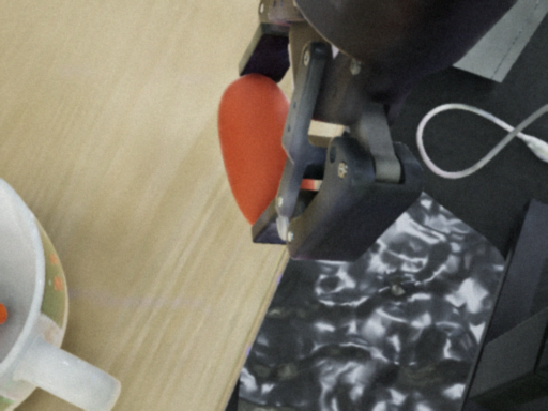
line length the surface at (546, 290) to the surface at (200, 404): 36.0 inches
the surface at (193, 330) to the surface at (286, 169) straight line: 5.3 inches
the surface at (286, 169) depth: 11.0 inches
viewer distance to the surface at (200, 404): 14.4 inches
camera proximity the surface at (546, 290) vs the surface at (217, 26): the surface at (217, 26)
depth reading for the surface at (193, 330): 14.9 inches
